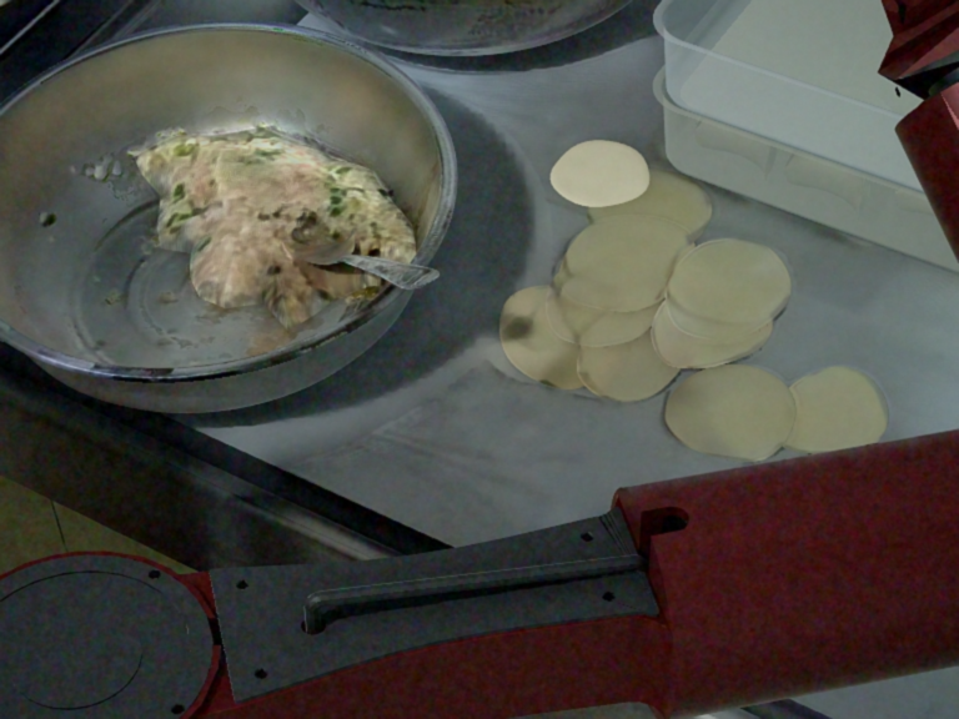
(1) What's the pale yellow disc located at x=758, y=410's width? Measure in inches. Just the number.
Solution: 2.5
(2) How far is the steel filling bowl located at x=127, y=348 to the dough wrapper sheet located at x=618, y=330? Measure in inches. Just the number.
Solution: 10.1
